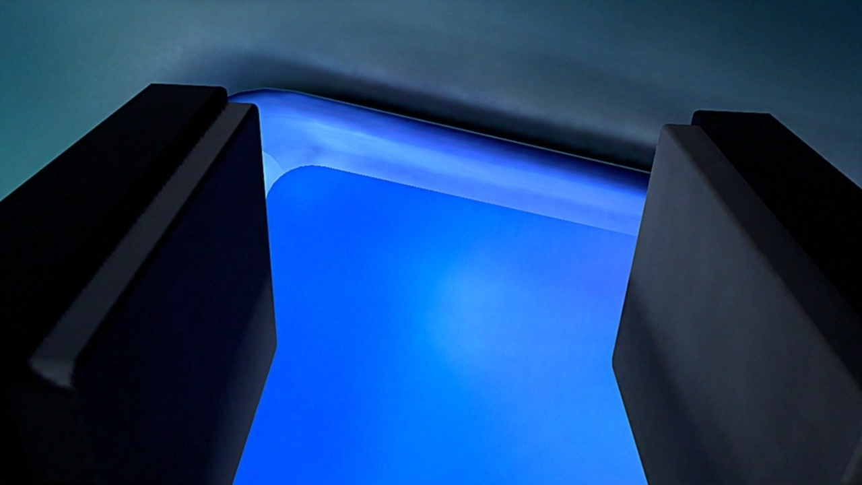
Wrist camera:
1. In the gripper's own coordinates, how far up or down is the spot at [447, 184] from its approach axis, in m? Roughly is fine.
down: 0.05m
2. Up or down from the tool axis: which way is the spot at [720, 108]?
down
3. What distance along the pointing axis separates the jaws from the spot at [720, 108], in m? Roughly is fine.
0.12m
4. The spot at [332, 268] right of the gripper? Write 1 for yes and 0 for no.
0
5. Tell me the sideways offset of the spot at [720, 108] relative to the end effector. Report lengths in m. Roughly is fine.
right: 0.07m
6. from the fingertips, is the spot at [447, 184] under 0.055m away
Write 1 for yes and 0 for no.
0
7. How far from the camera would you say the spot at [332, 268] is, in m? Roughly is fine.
0.21m
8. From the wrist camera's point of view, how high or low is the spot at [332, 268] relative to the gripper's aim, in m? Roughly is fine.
down: 0.07m
